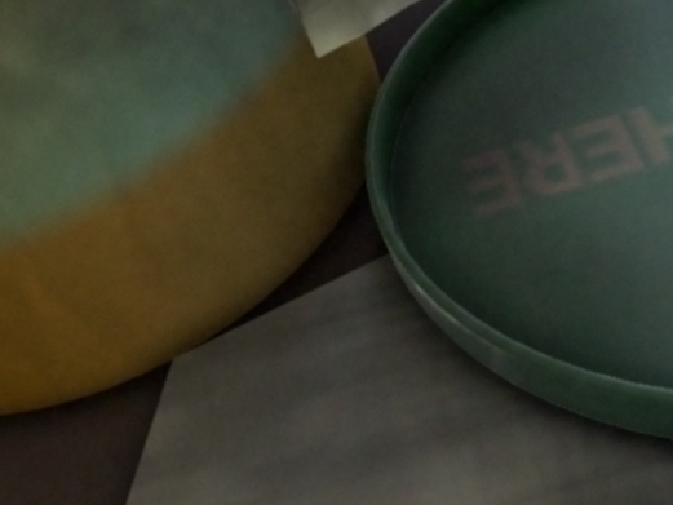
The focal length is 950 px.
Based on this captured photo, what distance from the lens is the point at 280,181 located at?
0.349 feet

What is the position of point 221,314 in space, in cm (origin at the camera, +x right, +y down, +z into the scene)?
(-1.2, 0.7, 10.9)

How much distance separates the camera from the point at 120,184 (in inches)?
3.71

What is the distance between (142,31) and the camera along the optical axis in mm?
88

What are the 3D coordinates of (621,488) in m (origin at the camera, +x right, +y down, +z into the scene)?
(0.024, 0.020, 0.080)

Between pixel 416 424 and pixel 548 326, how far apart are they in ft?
0.052

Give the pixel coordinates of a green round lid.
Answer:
(565,176)

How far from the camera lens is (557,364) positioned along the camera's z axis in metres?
0.081

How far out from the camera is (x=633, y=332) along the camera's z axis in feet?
0.285

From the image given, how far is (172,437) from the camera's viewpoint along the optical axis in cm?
10.0

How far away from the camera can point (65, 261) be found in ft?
0.319

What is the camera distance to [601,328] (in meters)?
0.089
